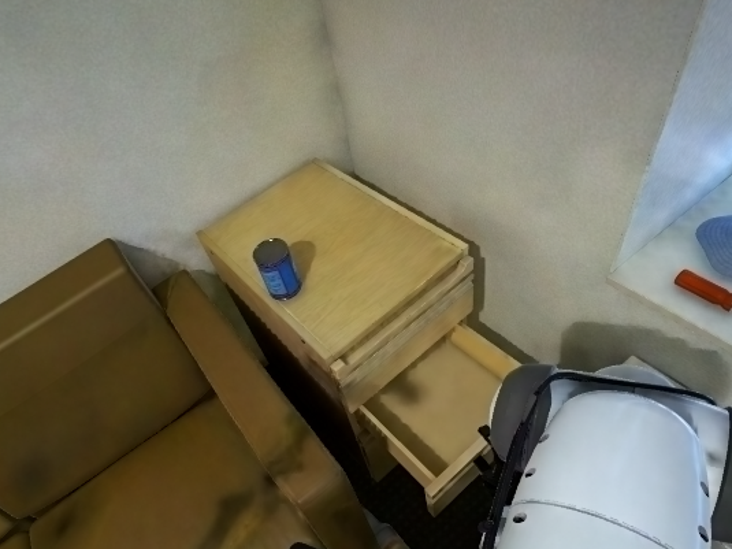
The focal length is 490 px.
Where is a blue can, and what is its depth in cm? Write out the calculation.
Location: (277, 259)
Edge pixels: (265, 241), (291, 297)
Size in the image = sqrt((291 - 265)^2 + (297 - 241)^2) = 62 px
True size ≈ 13.2 cm
Depth = focal length * true size / size in the image = 490 * 13.2 / 62 = 104.3 cm
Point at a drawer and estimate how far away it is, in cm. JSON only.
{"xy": [352, 392], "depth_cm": 102.2}
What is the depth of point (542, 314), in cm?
110.3
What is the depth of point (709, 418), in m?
0.371
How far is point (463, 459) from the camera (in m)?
0.964
